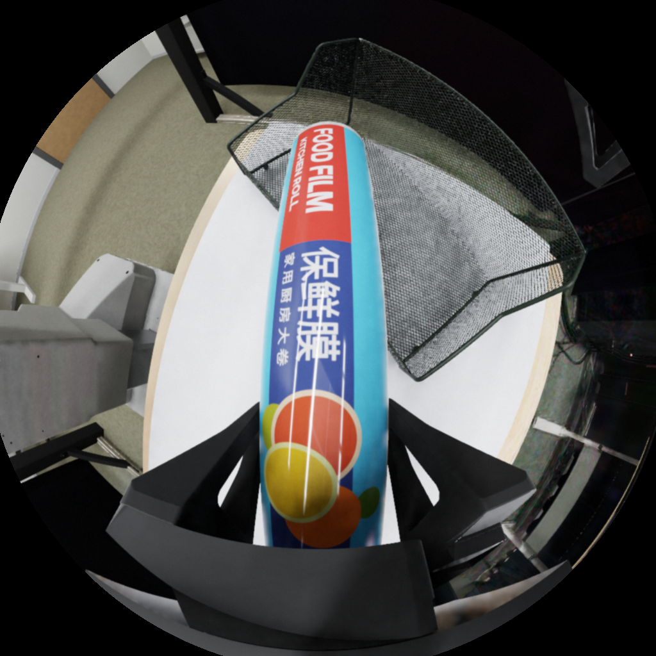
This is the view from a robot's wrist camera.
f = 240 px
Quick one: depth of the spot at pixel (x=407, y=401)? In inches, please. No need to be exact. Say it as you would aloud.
Ten inches

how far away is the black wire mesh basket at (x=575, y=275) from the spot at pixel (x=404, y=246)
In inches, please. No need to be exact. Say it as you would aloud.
Seven inches

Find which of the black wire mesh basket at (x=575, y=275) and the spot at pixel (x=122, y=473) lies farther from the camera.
The spot at pixel (x=122, y=473)

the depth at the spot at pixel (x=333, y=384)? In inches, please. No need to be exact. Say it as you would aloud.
Three inches

